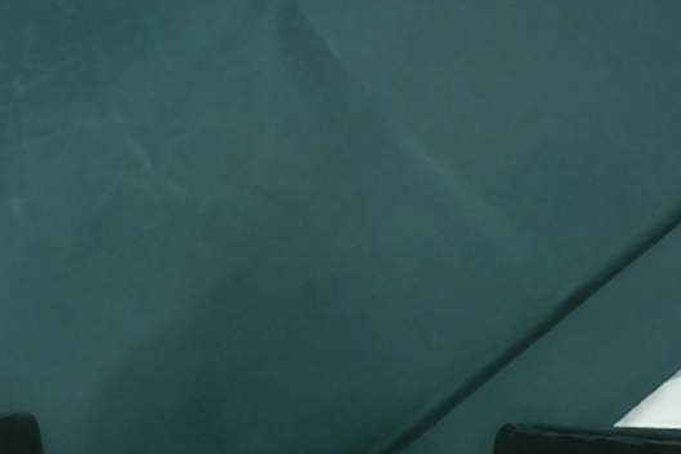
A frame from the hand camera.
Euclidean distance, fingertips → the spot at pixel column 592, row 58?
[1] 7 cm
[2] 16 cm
[1] 7 cm
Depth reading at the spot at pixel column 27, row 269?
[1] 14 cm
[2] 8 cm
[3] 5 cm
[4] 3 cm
[1] 14 cm
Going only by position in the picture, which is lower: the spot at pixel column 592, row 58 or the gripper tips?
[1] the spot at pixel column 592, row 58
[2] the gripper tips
[2] the gripper tips
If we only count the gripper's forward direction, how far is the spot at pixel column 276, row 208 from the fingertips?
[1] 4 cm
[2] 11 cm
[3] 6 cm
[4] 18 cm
[1] 4 cm
